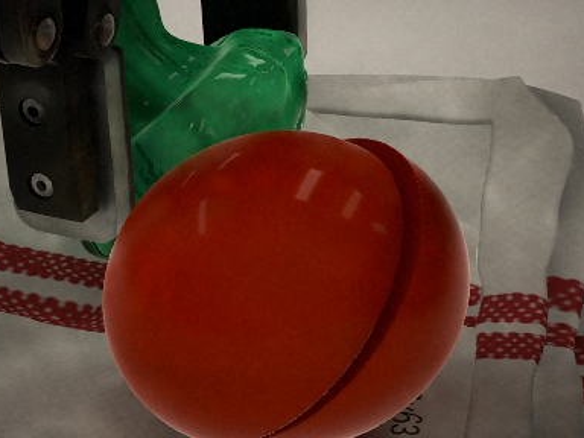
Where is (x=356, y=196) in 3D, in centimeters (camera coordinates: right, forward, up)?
(1.0, 30.5, 0.3)

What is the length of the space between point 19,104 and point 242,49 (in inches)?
2.04

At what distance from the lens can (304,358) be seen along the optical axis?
11.89 inches

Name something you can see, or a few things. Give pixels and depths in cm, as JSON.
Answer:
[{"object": "red ball", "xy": [434, 253], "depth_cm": 30.6}]

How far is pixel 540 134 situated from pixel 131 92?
89mm

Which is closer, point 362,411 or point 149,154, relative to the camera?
point 362,411

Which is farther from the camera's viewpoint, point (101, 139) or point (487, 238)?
point (487, 238)

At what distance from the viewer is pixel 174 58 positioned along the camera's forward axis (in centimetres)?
37.7

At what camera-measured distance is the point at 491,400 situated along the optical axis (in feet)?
1.092

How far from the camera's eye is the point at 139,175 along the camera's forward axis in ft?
1.190

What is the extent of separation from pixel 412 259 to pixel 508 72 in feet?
0.660

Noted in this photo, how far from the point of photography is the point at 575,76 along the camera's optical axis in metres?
0.494

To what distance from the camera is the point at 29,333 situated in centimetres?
36.6

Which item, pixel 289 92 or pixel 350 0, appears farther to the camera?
pixel 350 0

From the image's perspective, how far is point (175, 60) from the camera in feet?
1.236

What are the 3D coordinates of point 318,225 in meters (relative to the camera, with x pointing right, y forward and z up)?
(0.004, 0.301, -0.001)

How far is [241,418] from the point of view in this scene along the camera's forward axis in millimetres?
310

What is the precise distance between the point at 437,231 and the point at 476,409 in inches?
1.51
